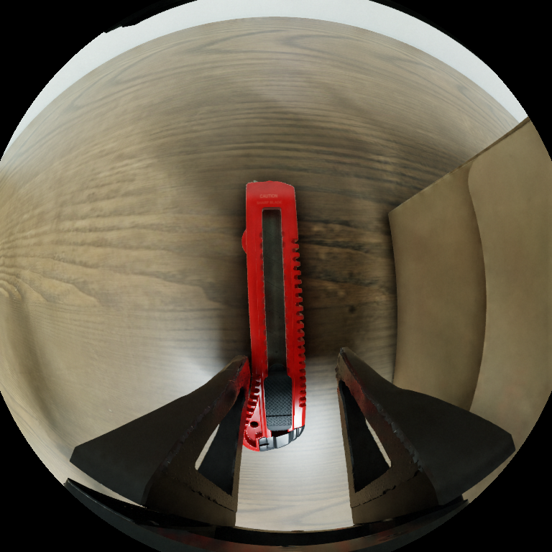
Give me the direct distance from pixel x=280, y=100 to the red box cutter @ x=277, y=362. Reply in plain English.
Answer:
Best guess: 6.3 inches.
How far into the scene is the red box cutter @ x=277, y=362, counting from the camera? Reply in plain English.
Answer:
Around 3.6 inches.
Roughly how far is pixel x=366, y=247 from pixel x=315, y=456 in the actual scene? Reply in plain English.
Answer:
Best guess: 5.4 inches.
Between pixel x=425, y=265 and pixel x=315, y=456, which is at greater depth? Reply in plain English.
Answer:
Pixel x=315, y=456 is more distant.
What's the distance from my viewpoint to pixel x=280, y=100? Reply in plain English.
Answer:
Close to 4.1 inches.
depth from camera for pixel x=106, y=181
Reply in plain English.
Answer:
Roughly 3.9 inches.
